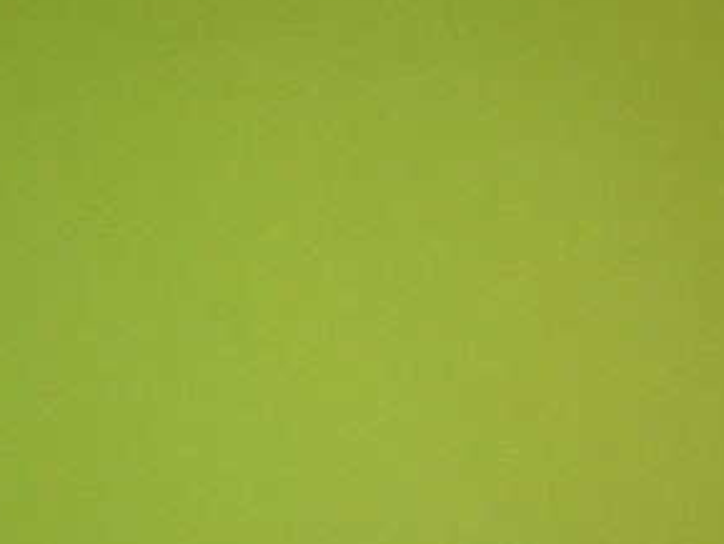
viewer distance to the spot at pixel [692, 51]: 7.4 centimetres
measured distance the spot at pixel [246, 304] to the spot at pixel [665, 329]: 2.3 centimetres
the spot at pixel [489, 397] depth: 7.4 centimetres
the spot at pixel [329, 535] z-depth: 7.4 centimetres
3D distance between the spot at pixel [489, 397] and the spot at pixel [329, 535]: 1.2 centimetres
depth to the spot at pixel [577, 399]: 7.4 centimetres
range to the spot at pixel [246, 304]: 7.5 centimetres
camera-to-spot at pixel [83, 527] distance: 7.3 centimetres
